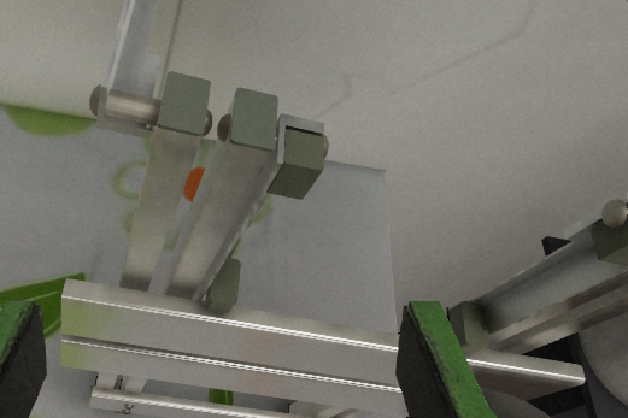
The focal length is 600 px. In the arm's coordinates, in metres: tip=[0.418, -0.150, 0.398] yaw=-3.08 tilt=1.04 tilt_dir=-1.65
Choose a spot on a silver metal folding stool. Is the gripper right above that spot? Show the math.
Silver metal folding stool: at (188, 345)
Going straight down, the gripper lands: below the picture
Gap right in the picture ≈ 0.015 m
Gap up in the picture ≈ 0.033 m
Picture right, in the arm's axes = (cos(yaw), sin(yaw)) = (cos(-3.08), sin(-3.08)) = (-0.998, -0.062)
Picture up, in the arm's axes = (-sin(yaw), cos(yaw)) = (0.062, -0.998)
Move = gap right · picture right + gap up · picture up = 0.015 · (-0.998, -0.062) + 0.033 · (0.062, -0.998) = (-0.013, -0.034) m
Target = tip + move = (0.418, -0.150) + (-0.013, -0.034) = (0.405, -0.184) m
Length of the move = √((-0.013)² + (-0.034)²) = 0.036 m
Lined up (within 0.02 m)? 0.036 ≥ 0.02, so no
